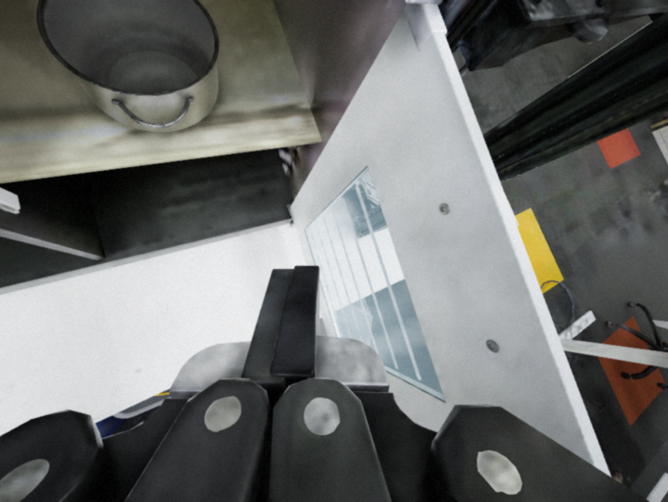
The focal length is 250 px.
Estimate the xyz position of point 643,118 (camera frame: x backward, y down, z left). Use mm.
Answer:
(-450, -212, -486)

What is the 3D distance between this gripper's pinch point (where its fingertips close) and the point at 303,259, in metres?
0.446

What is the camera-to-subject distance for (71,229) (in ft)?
0.885

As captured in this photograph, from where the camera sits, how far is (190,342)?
1.376 ft

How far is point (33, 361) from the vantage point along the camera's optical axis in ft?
1.113

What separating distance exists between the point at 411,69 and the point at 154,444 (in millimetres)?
181

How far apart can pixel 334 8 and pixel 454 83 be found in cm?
15.4

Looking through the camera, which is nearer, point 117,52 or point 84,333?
point 117,52

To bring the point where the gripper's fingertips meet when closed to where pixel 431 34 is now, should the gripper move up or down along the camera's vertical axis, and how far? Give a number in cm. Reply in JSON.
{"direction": "up", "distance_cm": 12.0}

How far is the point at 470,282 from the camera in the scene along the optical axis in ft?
0.481

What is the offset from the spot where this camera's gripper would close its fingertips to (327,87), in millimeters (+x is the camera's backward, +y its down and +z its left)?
(-172, -175, -3)

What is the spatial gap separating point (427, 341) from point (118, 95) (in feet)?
0.965

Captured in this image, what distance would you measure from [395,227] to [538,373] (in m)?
0.111

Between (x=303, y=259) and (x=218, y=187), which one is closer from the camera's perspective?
(x=218, y=187)

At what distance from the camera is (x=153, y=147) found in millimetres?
221

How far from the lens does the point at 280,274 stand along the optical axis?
66mm

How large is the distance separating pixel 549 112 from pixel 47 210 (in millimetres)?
480

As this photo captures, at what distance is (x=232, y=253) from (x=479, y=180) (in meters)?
0.436

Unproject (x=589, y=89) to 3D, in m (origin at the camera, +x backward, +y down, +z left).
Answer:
(-0.198, -0.116, -0.180)

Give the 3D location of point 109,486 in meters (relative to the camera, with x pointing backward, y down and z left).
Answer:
(-0.027, 0.027, 0.026)

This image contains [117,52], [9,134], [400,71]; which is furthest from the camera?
[117,52]

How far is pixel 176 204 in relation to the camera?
37.6cm

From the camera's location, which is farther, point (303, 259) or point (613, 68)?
point (303, 259)

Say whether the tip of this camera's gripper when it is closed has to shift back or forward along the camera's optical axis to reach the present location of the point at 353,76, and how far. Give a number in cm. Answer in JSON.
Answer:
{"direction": "forward", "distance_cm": 13.3}

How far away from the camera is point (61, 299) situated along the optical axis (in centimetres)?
36.3

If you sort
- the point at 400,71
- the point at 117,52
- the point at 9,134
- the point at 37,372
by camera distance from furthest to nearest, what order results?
the point at 37,372
the point at 117,52
the point at 9,134
the point at 400,71

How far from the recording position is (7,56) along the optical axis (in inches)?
7.55
